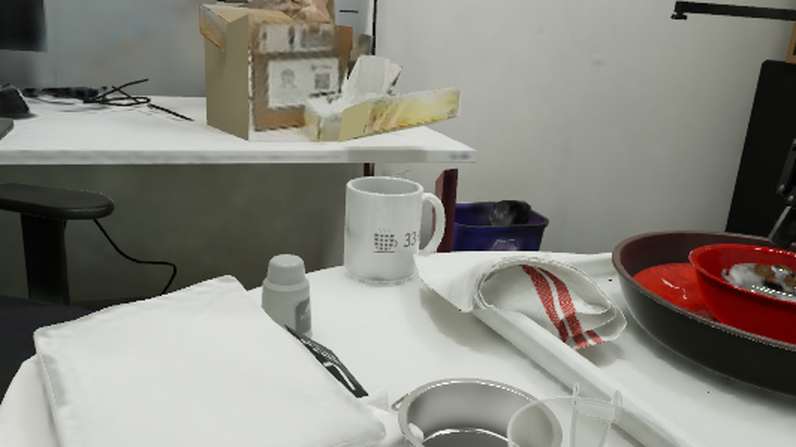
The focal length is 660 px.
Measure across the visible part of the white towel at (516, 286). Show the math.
Physical size ≈ 20.7 cm
Endpoints: (428, 257), (626, 323)
Size in pixels = sqrt((626 - 428)^2 + (323 - 257)^2) = 209 px
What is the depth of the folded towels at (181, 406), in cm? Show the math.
Physical size ≈ 14.4 cm
Endpoints: (59, 443), (321, 364)
Size in pixels = sqrt((321 - 59)^2 + (443 - 364)^2) = 274 px
Distance = focal length * physical size / size in pixels = 660 * 14.4 / 274 = 34.7 cm
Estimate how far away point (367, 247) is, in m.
0.686
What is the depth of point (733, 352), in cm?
51.1
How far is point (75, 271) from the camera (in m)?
2.010
